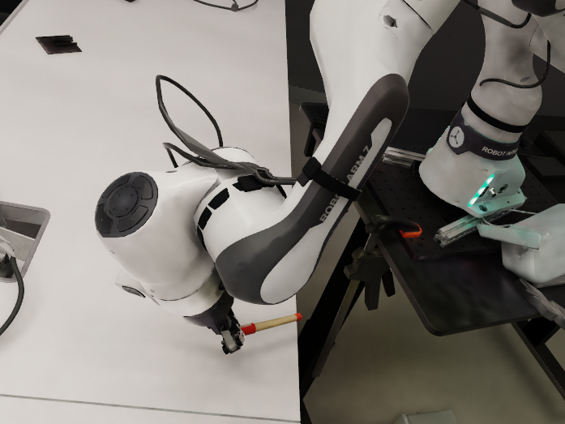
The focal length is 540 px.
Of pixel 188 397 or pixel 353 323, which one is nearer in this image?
pixel 188 397

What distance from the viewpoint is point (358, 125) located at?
46.0 cm

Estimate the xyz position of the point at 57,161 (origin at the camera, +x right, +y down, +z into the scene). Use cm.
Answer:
(-41.2, -9.2, 102.6)

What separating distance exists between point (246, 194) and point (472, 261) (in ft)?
1.86

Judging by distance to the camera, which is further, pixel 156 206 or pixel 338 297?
pixel 338 297

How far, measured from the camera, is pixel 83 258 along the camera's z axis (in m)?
0.88

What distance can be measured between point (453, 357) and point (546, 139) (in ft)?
2.99

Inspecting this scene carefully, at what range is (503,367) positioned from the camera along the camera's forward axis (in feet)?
6.24

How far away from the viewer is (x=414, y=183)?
104.4 cm

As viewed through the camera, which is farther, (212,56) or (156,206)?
(212,56)

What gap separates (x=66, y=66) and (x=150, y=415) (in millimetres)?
858

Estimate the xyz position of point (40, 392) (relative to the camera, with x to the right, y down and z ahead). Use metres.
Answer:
(-0.309, 0.232, 0.709)

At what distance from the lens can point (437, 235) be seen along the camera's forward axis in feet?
3.06

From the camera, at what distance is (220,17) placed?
1661 millimetres

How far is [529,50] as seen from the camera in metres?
0.81

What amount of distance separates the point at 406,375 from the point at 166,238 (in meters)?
1.46

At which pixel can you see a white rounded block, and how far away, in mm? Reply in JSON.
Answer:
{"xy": [563, 232], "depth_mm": 885}

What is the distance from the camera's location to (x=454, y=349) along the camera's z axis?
1909mm
